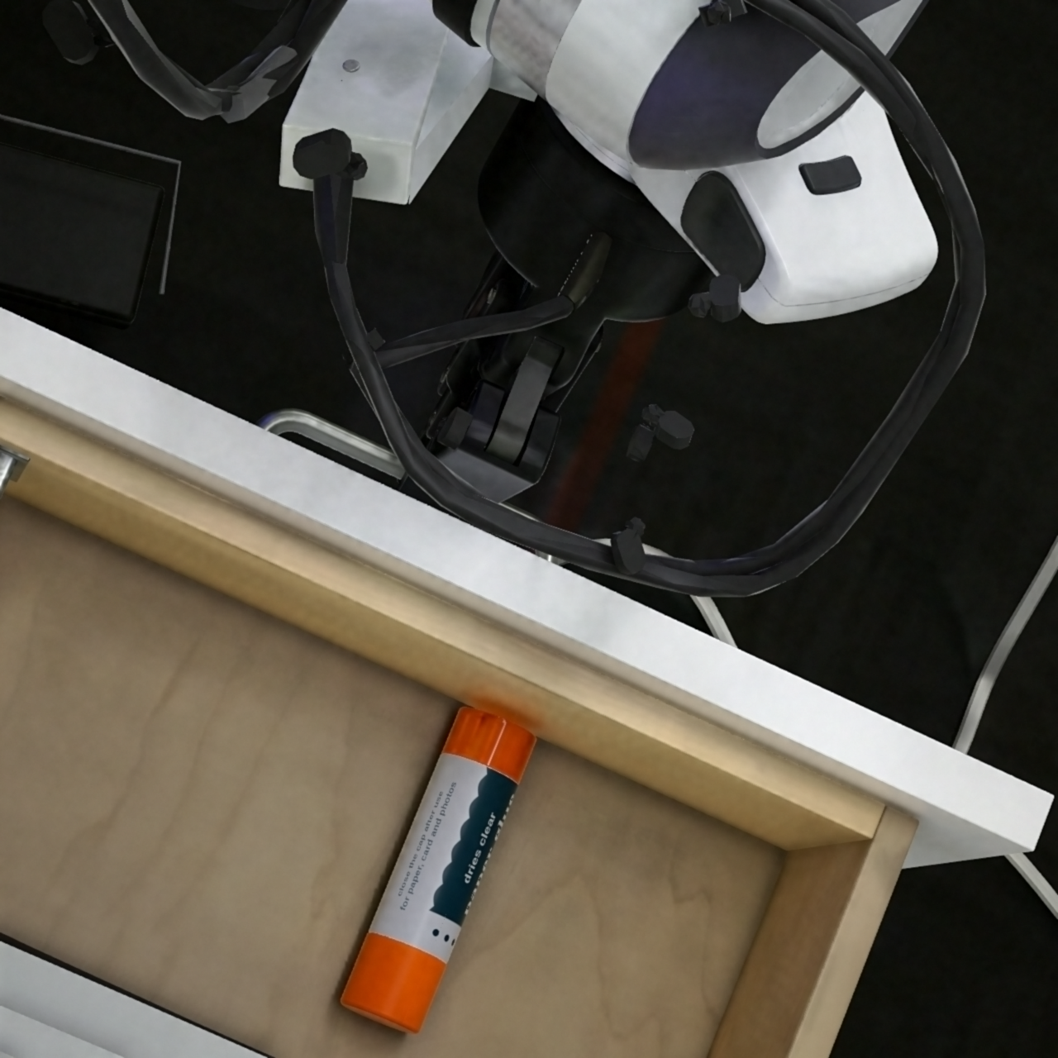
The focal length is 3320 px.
Operator: To pick up the glue stick near [476, 804], how wide is it across? A rough figure will do.
Robot: 1 in
Operator: Estimate the physical length of the glue stick near [476, 804] from the picture. A rough figure will do.
Robot: 3 in
Operator: i need the depth for the glue stick near [476, 804]
A rough figure will do.
Robot: 42 in
